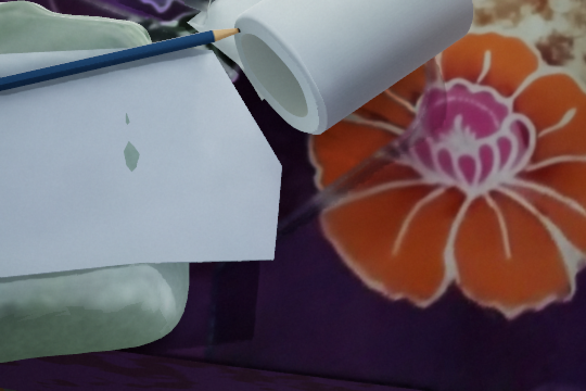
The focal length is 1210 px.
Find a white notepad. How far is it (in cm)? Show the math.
Pixel: (59, 196)
Opposite edges: (130, 61), (143, 262)
Span in the image = √((143 − 130)² + (262 − 61)²) = 201 px
Physical span ≈ 10.7 cm
Distance from the camera = focal length × physical span / span in the image = 1210 × 10.7 / 201 = 64.4 cm
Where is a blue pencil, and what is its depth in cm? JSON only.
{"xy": [50, 73], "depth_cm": 61.0}
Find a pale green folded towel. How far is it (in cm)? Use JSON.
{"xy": [156, 301], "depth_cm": 59.7}
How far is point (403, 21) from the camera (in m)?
0.629
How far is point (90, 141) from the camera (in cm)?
60.8
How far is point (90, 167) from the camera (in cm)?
60.4
